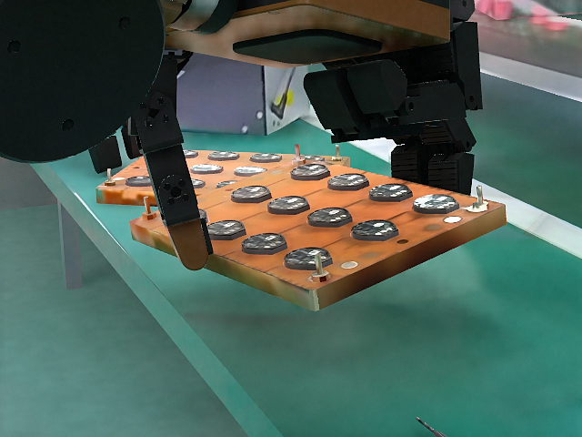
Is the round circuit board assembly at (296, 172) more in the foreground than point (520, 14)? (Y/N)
Y.
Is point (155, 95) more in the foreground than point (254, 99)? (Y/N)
Y.
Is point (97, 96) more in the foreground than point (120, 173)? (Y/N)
Y.
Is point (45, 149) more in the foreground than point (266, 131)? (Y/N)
Y.
